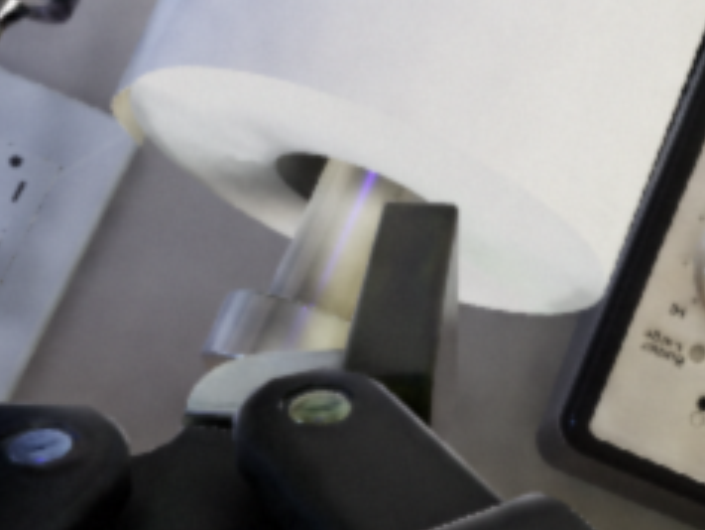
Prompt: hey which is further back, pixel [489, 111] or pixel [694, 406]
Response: Pixel [694, 406]

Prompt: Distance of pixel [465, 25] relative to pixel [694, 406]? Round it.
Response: 31cm

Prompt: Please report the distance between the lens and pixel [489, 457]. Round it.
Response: 65cm

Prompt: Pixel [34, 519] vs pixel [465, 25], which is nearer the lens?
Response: Pixel [34, 519]

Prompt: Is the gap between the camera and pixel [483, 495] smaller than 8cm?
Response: No

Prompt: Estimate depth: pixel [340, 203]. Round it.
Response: 32cm

